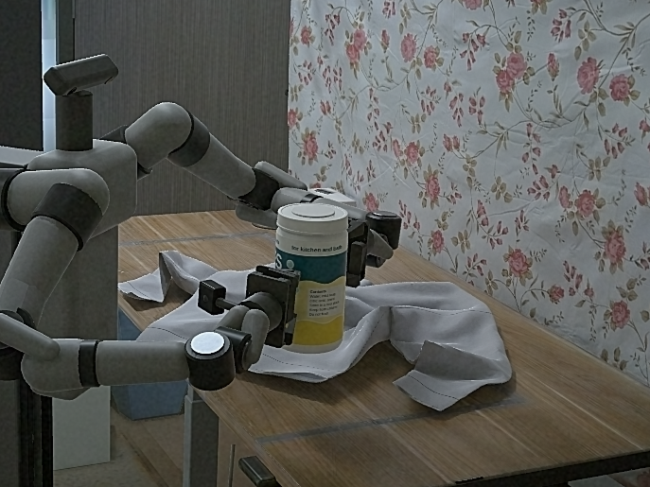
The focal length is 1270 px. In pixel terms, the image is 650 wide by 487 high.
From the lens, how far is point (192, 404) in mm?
3219

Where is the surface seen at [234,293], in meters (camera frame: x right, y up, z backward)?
(-0.172, -0.095, -2.406)

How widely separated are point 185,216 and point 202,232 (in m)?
0.144

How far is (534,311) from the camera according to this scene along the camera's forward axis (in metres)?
2.537

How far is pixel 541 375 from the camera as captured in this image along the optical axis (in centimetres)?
223.1

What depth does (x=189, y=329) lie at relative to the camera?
227.3 cm

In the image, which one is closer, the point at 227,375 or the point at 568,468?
the point at 227,375

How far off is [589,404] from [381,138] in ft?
3.503

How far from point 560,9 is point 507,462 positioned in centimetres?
92.8

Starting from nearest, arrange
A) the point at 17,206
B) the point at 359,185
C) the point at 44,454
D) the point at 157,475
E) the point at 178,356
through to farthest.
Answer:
the point at 178,356 < the point at 17,206 < the point at 44,454 < the point at 359,185 < the point at 157,475

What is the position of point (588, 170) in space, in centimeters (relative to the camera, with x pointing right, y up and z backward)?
(48.6, 13.4, -237.2)

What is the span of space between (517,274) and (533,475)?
0.764m

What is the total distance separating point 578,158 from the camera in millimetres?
2394

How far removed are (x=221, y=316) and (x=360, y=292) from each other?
27.9 centimetres

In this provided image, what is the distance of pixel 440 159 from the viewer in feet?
9.154

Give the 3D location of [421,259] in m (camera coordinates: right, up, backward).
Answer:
(0.217, -0.036, -2.865)

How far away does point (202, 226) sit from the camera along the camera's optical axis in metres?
3.027

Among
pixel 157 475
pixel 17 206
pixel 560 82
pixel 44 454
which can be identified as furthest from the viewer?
pixel 157 475

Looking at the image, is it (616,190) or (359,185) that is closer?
(616,190)

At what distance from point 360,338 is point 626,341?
1.652 feet

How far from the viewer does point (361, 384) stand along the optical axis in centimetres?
214.7

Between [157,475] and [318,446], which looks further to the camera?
[157,475]

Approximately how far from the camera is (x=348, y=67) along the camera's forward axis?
10.196 ft
